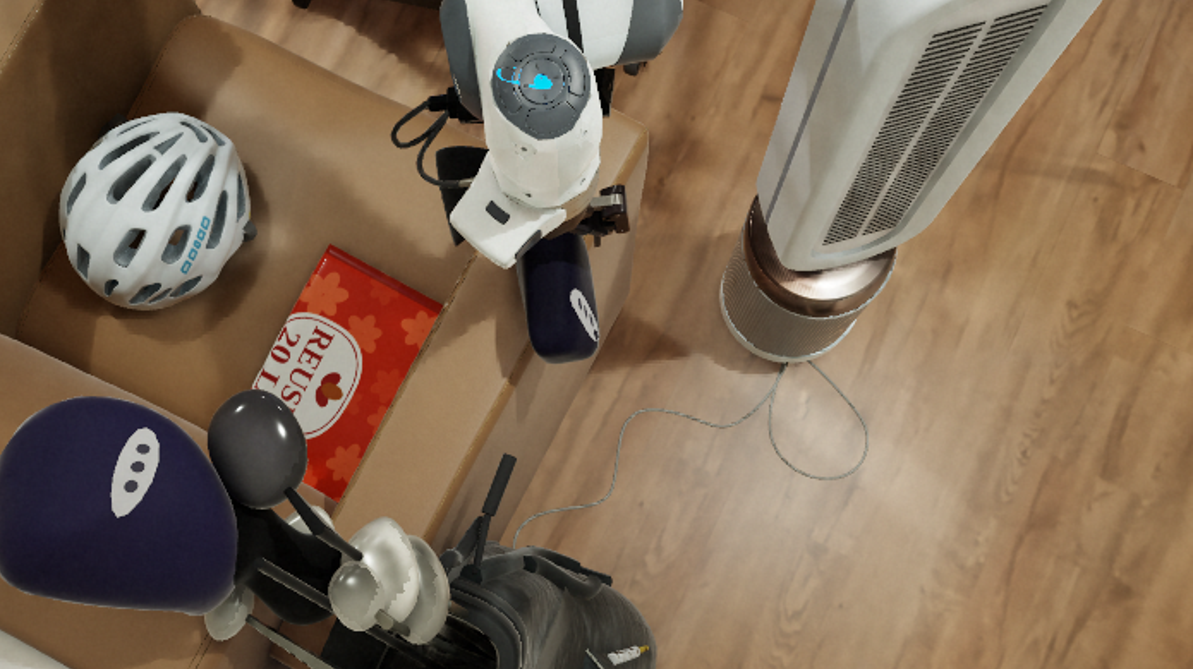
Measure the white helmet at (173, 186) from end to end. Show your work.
Actual span ≈ 24.3 cm
Edge pixels: (84, 281), (223, 135)
Span in pixels = √((223 - 84)² + (281 - 135)²) = 202 px
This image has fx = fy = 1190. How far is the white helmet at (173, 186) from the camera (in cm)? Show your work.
Distance from the camera = focal length × actual span / span in pixels = 1190 × 24.3 / 202 = 143.2 cm
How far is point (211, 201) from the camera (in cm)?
139.3
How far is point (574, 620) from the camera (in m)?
1.401
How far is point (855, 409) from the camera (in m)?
1.897
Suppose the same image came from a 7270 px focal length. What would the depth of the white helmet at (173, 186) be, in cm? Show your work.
Distance from the camera = focal length × actual span / span in pixels = 7270 × 24.3 / 202 = 874.6 cm
